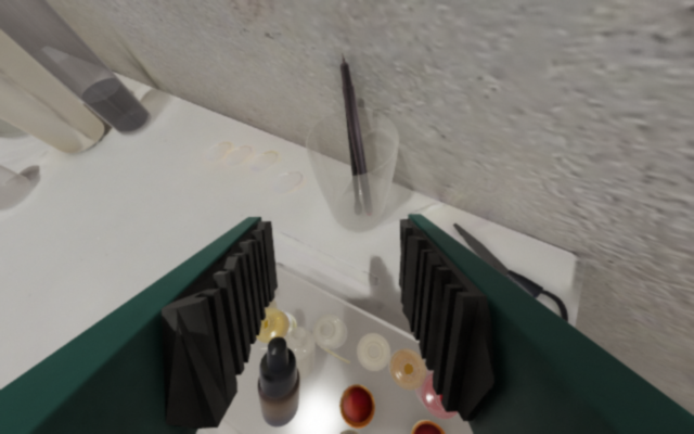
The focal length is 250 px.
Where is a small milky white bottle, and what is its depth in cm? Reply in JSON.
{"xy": [373, 355], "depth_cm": 20.8}
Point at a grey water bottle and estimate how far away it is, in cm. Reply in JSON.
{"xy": [59, 43], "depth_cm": 27.7}
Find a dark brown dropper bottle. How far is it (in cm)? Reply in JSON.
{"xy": [271, 407], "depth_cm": 16.2}
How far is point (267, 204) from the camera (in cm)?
29.7
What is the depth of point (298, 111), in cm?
27.1
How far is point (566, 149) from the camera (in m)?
0.16
